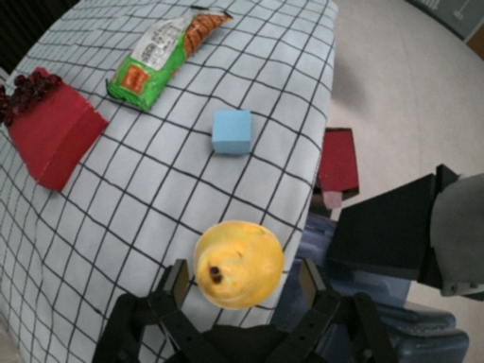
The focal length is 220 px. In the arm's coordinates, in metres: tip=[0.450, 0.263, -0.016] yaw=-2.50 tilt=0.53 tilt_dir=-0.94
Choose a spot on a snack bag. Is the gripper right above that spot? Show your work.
Snack bag: pixel (131, 83)
Going straight down, the gripper lands at: (243, 260)
Offset right in the image ≈ -0.135 m
Offset up in the image ≈ 0.194 m
Image right, in the arm's axes = (cos(yaw), sin(yaw)) = (cos(-2.50), sin(-2.50)) = (-0.801, -0.598)
Image up, in the arm's axes = (-sin(yaw), cos(yaw)) = (0.598, -0.801)
Move = offset right × image right + offset up × image up = -0.135 × (-0.801, -0.598) + 0.194 × (0.598, -0.801) = (0.224, -0.075) m
Target = tip + move = (0.450, 0.263) + (0.224, -0.075) = (0.674, 0.188) m
Length of the move = √(0.224² + (-0.075)²) = 0.236 m
Lined up (within 0.02 m)? 0.236 ≥ 0.02, so no
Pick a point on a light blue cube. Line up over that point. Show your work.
Light blue cube: pixel (226, 131)
Going straight down, the gripper lands at: (243, 260)
Offset right in the image ≈ -0.015 m
Offset up in the image ≈ 0.117 m
Image right, in the arm's axes = (cos(yaw), sin(yaw)) = (cos(-2.50), sin(-2.50)) = (-0.801, -0.598)
Image up, in the arm's axes = (-sin(yaw), cos(yaw)) = (0.598, -0.801)
Move = offset right × image right + offset up × image up = -0.015 × (-0.801, -0.598) + 0.117 × (0.598, -0.801) = (0.082, -0.085) m
Target = tip + move = (0.450, 0.263) + (0.082, -0.085) = (0.532, 0.178) m
Length of the move = √(0.082² + (-0.085)²) = 0.118 m
Lined up to begin with (within 0.02 m)? 0.118 ≥ 0.02, so no
